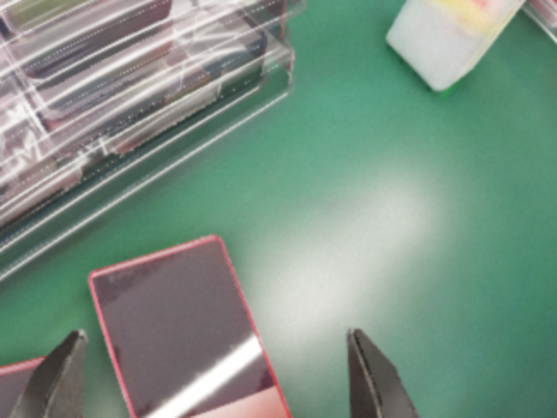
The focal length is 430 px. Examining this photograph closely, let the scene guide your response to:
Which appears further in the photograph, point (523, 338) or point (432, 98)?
point (432, 98)

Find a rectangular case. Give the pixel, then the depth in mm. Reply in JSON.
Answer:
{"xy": [197, 379], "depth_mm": 155}

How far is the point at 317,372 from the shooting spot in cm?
18.6

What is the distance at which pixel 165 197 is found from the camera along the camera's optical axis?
200mm

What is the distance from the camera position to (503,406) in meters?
0.199

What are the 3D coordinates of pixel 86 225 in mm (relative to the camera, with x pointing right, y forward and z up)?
(-89, 186, -8)

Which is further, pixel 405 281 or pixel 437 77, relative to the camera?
pixel 437 77

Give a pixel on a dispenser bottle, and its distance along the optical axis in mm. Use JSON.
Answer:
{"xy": [437, 36], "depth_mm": 241}

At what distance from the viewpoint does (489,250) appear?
233mm

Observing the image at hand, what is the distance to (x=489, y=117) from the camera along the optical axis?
0.276m

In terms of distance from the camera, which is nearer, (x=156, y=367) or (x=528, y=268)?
(x=156, y=367)

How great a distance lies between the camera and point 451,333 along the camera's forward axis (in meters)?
0.208

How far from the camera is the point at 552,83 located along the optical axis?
31.8 centimetres

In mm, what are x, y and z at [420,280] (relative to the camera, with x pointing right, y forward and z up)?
(75, 216, -37)

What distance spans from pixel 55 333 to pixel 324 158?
160 millimetres

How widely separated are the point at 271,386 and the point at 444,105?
208 mm

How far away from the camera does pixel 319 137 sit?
0.234 meters

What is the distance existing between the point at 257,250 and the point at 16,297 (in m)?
0.115

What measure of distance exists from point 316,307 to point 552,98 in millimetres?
279
